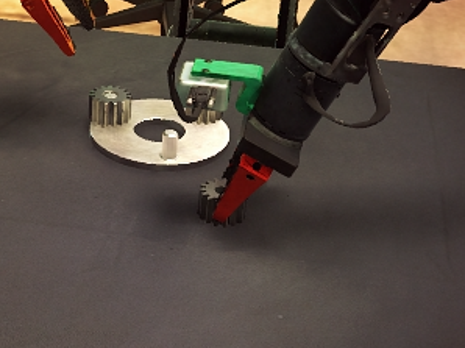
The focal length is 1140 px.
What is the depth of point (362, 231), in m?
0.982
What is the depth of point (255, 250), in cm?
95.3
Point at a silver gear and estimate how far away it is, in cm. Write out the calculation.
Location: (122, 116)
Edges: (88, 106), (131, 106)
Size in the image = 131 - 88 = 43 px
Real size ≈ 4.1 cm
Distance = focal length * real size / size in the image = 1140 * 4.1 / 43 = 108.7 cm
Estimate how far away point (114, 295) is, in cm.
89.3
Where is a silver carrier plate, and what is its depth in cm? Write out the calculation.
Location: (170, 158)
Edges: (88, 135), (228, 135)
Size in the image = 228 - 88 = 140 px
Real size ≈ 13.7 cm
Distance = focal length * real size / size in the image = 1140 * 13.7 / 140 = 111.6 cm
